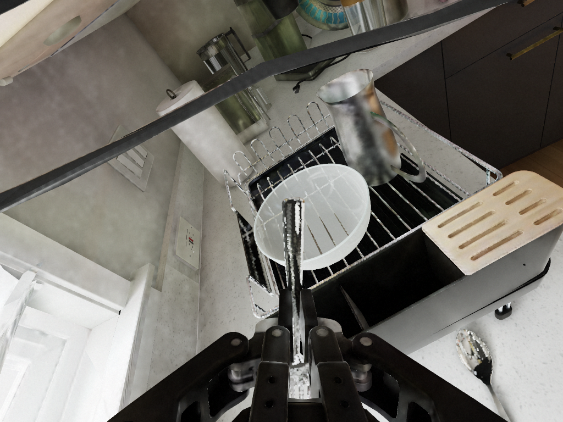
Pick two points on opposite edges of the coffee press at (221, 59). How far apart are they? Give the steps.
True size ~ 18.3 cm
Edges: (208, 68), (243, 45)
Apparent size = sqrt((243 - 208)**2 + (68 - 45)**2) = 42 px
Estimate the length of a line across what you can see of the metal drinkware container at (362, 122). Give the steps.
True size ~ 17.7 cm
Edges: (337, 77), (393, 178)
Apparent size = sqrt((393 - 337)**2 + (178 - 77)**2) = 115 px
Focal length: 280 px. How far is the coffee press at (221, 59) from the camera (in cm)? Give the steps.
Distance = focal length * true size / apparent size = 280 * 18.3 / 42 = 122.0 cm
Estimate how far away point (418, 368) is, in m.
0.107
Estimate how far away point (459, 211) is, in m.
0.266
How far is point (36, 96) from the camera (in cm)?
53.1
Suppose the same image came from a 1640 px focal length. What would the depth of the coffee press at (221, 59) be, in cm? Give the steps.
Distance = focal length * true size / apparent size = 1640 * 18.3 / 42 = 714.6 cm
